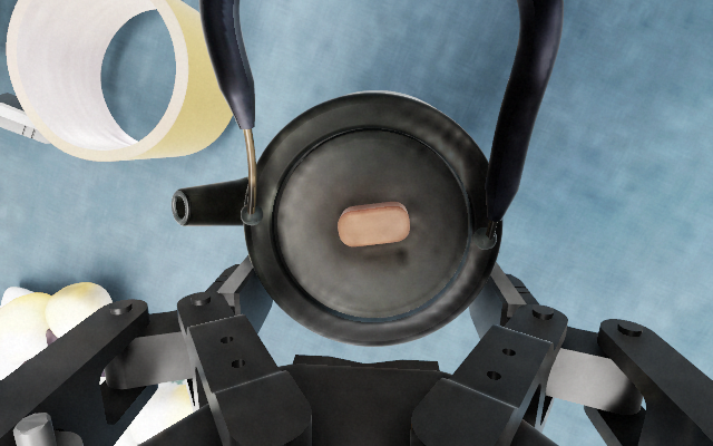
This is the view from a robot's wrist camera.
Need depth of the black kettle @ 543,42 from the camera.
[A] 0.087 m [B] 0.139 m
[A] 0.087 m
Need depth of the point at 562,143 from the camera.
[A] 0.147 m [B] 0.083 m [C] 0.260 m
[C] 0.260 m
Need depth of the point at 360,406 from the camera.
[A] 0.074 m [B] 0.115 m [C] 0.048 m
[A] 0.074 m
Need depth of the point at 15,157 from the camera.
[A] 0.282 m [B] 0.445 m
[A] 0.282 m
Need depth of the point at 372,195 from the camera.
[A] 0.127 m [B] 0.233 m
[A] 0.127 m
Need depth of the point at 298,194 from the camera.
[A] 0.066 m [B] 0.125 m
[B] 0.125 m
